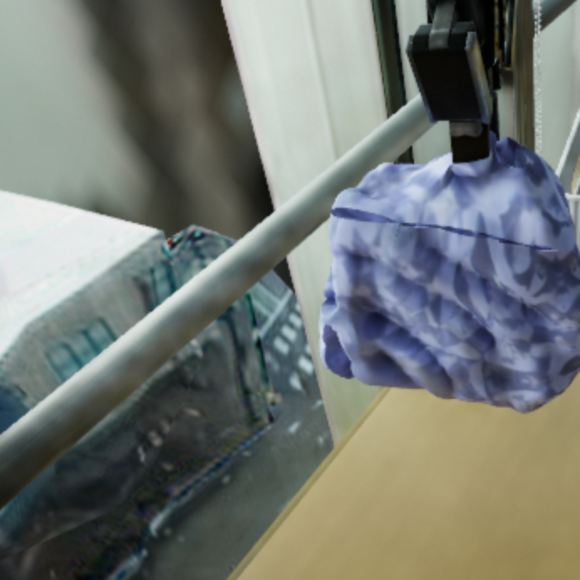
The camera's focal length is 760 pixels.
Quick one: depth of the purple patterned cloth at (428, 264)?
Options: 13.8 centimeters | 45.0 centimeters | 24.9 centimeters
45.0 centimeters
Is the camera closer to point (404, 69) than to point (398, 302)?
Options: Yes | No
No
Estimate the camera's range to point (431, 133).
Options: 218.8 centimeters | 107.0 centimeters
107.0 centimeters
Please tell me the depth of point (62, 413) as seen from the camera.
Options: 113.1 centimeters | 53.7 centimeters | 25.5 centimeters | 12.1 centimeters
53.7 centimeters
